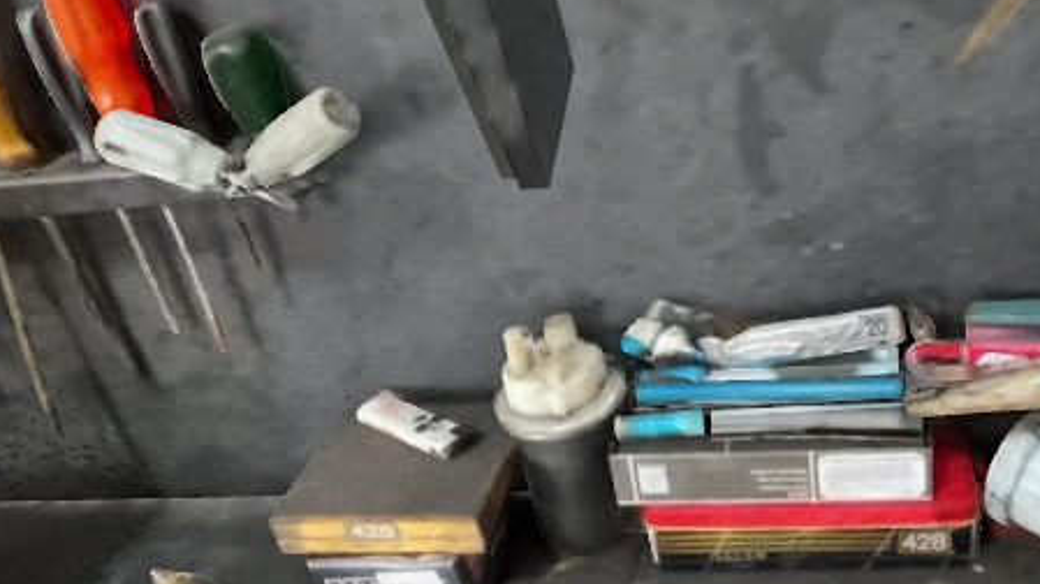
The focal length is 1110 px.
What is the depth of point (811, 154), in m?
0.505
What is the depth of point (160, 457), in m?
0.672
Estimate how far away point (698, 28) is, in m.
0.479
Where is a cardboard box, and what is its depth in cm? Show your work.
Location: (381, 513)
Edge pixels: (296, 479), (508, 479)
Apparent span = 508 - 296 = 212 px
Actual span ~ 11.3 cm
Depth = focal length * actual span / apparent span = 1110 * 11.3 / 212 = 59.2 cm
